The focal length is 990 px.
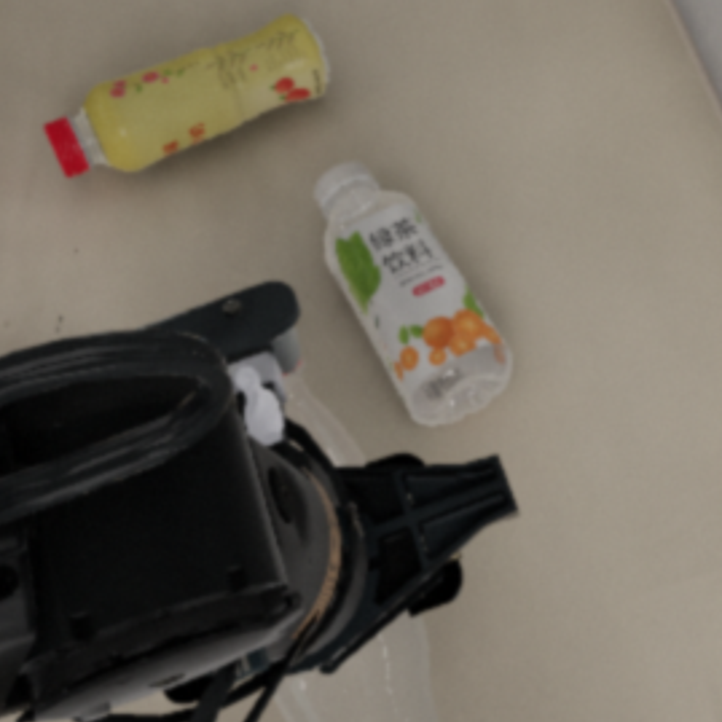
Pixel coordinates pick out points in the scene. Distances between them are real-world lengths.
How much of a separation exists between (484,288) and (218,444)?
0.447 m

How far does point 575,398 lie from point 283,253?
0.211 metres

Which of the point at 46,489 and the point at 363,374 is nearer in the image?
the point at 46,489

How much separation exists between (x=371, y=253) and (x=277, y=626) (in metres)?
0.390

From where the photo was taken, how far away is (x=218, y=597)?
0.202 meters

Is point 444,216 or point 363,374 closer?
point 363,374

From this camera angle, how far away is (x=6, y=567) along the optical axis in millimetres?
192

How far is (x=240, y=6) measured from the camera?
0.762 m

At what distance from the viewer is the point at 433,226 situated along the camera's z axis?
66.3 cm

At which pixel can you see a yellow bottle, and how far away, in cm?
(132, 106), 64.1 cm

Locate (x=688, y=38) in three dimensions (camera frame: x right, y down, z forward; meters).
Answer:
(0.259, -0.252, 0.732)

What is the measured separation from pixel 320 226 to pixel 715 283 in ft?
0.870

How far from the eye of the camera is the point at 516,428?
599 mm

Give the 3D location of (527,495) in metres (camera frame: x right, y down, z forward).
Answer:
(0.096, 0.074, 0.581)

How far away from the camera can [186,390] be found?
21.2 cm

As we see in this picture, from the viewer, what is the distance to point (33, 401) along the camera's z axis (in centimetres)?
20.4

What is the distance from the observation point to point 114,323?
641mm
